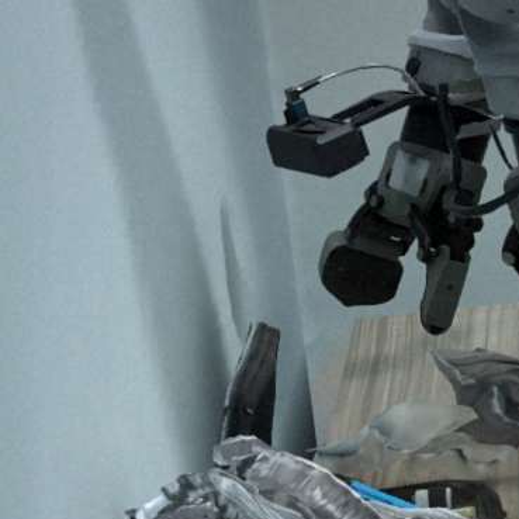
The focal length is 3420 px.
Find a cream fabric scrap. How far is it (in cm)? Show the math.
Location: (426, 447)
Opposite edges: (410, 401), (410, 480)
Span in the image = 480 - 401 = 79 px
Real span ≈ 5.2 cm
Depth = focal length · real span / span in the image = 3420 · 5.2 / 79 = 225.1 cm
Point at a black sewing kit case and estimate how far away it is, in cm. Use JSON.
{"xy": [245, 397], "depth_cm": 199.7}
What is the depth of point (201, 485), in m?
1.635
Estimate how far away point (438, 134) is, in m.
2.221
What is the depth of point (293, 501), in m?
1.763
